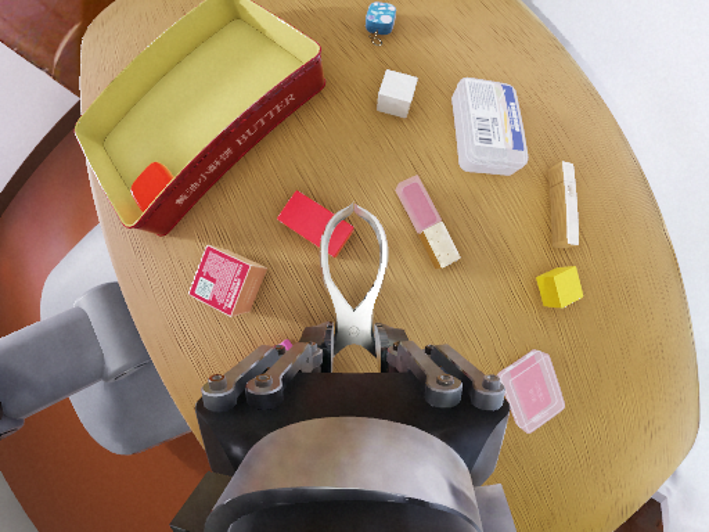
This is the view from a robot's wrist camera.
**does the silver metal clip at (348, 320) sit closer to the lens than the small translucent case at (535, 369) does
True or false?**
true

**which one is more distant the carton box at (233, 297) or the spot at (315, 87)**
the spot at (315, 87)

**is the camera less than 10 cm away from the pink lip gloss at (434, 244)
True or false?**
false

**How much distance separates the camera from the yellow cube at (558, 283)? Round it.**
25 cm

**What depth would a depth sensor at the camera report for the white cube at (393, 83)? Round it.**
26 cm

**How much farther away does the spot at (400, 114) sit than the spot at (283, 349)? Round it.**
16 cm

